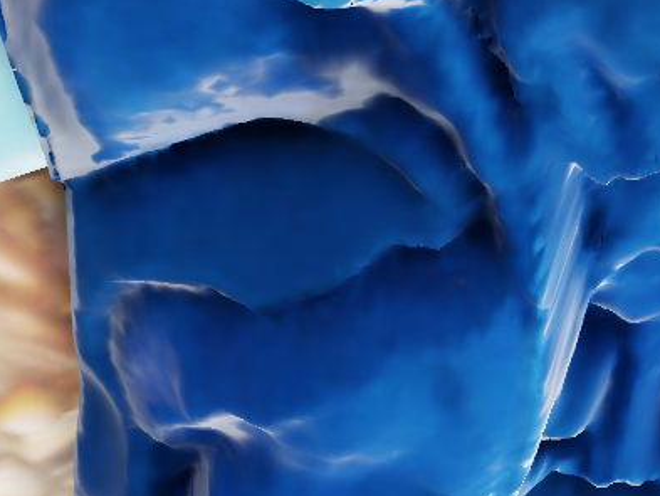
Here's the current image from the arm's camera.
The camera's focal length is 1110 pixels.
Between the surface at [345, 52] and the surface at [264, 273], the distance is 26 millimetres.
The surface at [247, 365] lies at roughly 127 millimetres from the camera.
The z-distance from the camera to the surface at [264, 273] is 124 millimetres.
In this image, the depth of the surface at [286, 202] is roughly 126 millimetres.
